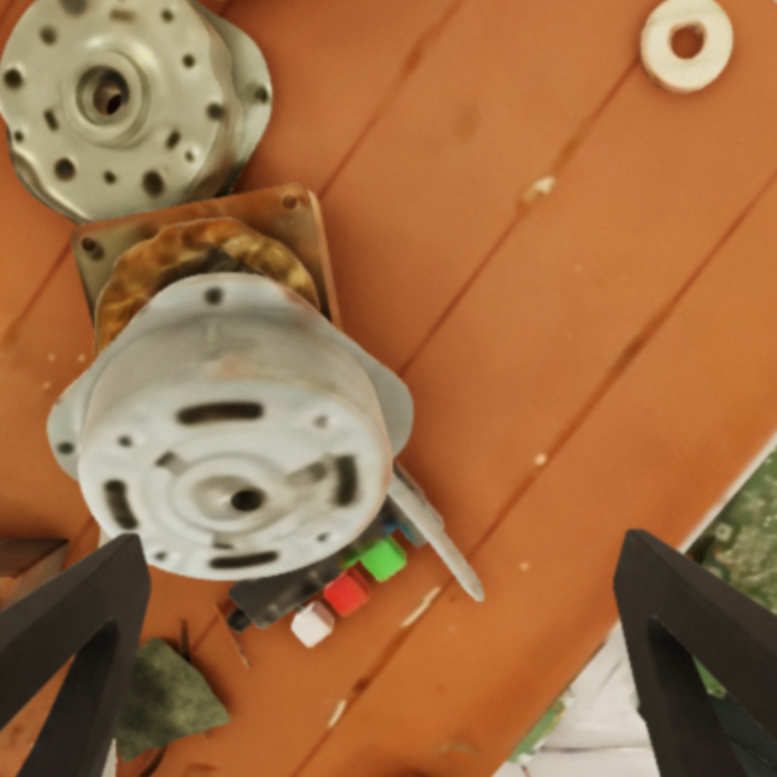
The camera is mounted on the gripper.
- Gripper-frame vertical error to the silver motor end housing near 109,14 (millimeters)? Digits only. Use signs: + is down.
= -86
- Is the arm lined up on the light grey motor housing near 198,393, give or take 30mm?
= no
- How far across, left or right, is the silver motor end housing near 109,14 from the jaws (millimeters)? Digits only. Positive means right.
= -83
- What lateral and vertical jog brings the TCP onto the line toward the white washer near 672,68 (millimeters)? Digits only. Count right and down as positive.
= (+95, -71)
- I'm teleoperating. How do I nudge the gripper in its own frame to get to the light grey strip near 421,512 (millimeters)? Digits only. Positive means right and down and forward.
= (+14, +59, +81)
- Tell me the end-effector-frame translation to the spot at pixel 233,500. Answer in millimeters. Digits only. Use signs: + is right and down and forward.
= (-40, +29, +50)
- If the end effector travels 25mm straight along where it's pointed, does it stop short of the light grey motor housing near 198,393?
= yes
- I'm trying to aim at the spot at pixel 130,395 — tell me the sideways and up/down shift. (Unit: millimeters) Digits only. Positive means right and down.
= (-58, -10)
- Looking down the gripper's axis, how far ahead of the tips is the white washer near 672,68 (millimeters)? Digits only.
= 153
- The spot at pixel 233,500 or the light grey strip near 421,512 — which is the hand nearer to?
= spot at pixel 233,500
